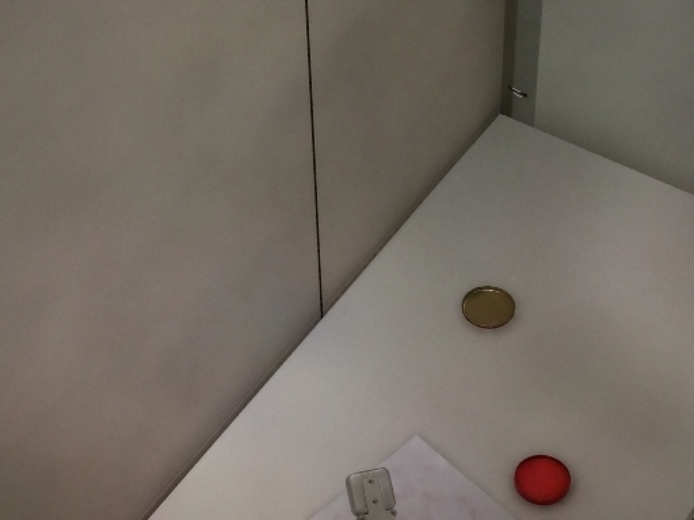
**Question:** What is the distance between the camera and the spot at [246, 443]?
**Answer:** About 200cm from the camera.

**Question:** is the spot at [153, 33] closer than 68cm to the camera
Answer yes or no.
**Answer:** No.

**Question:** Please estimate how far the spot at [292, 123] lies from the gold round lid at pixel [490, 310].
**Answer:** 41cm

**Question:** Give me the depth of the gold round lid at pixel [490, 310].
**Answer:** Its depth is about 213cm.

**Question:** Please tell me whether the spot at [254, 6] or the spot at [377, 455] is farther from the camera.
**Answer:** The spot at [377, 455] is farther.

